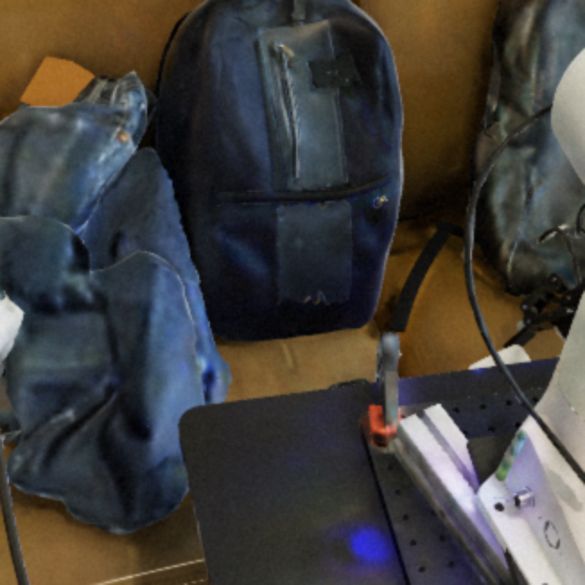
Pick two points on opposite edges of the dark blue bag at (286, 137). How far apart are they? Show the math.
Real span ≈ 28.8 cm
Opposite edges: (152, 137), (401, 137)
Apparent span = 401 - 152 = 249 px
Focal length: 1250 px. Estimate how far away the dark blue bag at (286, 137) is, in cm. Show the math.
Distance from the camera = focal length × real span / apparent span = 1250 × 28.8 / 249 = 144.6 cm
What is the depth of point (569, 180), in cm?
160.0
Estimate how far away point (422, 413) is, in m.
1.13
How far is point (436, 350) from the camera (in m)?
1.57
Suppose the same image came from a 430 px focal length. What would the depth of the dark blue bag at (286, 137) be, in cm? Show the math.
Distance from the camera = focal length × real span / apparent span = 430 × 28.8 / 249 = 49.7 cm
